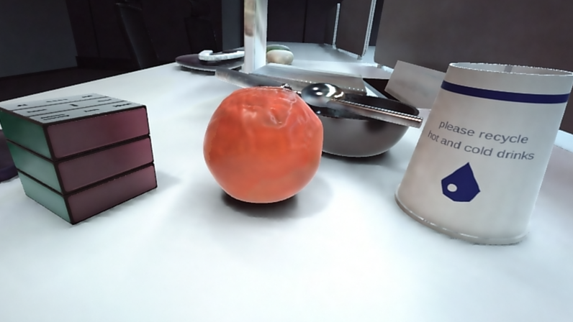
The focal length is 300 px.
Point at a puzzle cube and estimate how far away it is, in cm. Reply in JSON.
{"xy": [93, 137], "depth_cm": 16.2}
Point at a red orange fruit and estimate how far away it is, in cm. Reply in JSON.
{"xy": [250, 163], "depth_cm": 15.7}
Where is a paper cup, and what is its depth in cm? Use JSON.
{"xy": [504, 142], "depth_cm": 14.8}
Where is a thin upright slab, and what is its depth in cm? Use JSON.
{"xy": [253, 23], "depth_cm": 47.6}
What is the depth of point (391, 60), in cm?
93.0
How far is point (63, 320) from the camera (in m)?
0.11
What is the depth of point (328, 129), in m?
0.25
